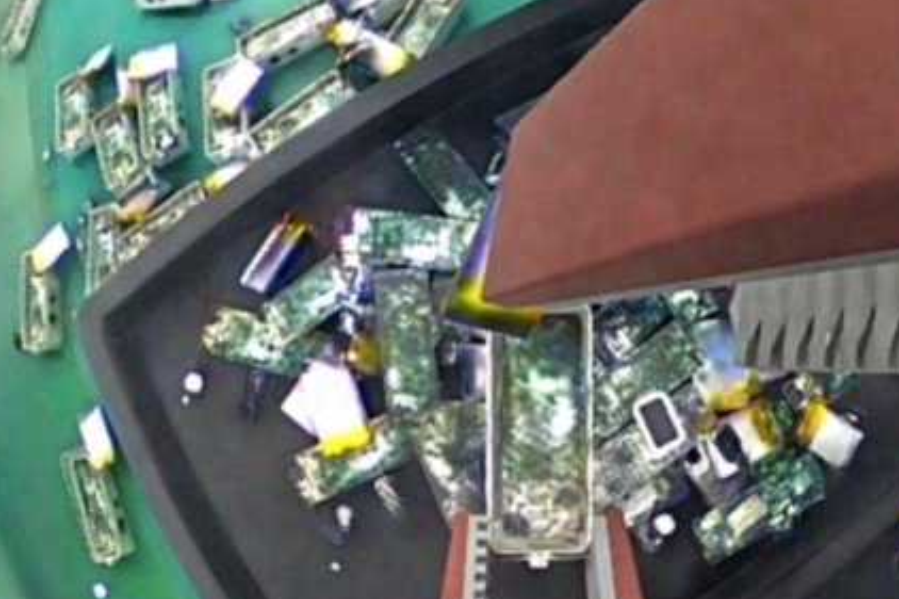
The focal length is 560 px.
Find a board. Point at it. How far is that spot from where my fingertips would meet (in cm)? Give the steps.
Where the fingertips would meet: at (538, 537), depth ≈ 11.9 cm
Board: at (388, 340), depth ≈ 17.8 cm
Ahead = object depth - fingertip depth = 17.8 - 11.9 = 5.9 cm
Right of the fingertips ≈ -4.7 cm
Down from the fingertips ≈ -4.3 cm
Distance = √(ahead² + right² + down²) = √(5.9² + (-4.7)² + (-4.3)²) = 8.7 cm
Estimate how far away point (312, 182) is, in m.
0.20
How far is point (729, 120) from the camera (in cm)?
2.3
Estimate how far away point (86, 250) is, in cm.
23.2
